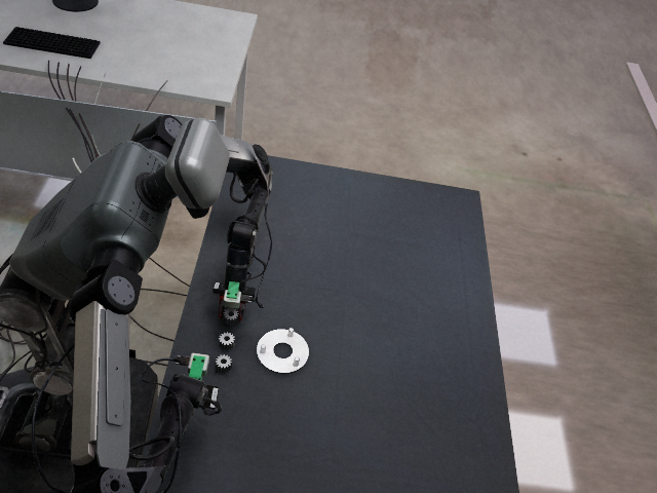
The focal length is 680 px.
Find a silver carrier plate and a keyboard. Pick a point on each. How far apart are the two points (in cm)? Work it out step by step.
Silver carrier plate: pixel (291, 367), depth ≈ 175.2 cm
Keyboard: pixel (47, 42), depth ≈ 281.6 cm
Offset across the image ≈ 158.0 cm
Depth offset = 281.6 − 175.2 = 106.4 cm
Distance = √(offset across the image² + depth offset²) = √(158.0² + 106.4²) = 190.5 cm
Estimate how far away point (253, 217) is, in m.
1.763
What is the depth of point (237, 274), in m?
1.749
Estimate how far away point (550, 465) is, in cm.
268.2
